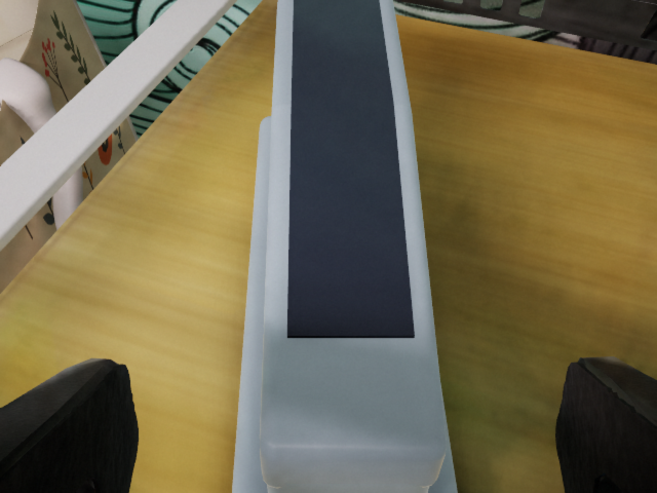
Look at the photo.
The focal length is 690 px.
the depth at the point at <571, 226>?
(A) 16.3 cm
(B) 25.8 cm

(A)

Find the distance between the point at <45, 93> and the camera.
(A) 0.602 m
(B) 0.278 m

(B)

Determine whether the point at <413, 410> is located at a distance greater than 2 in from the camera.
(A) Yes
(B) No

(A)

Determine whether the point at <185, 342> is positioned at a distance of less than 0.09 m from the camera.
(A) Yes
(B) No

(B)

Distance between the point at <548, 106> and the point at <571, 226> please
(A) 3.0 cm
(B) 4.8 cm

(B)

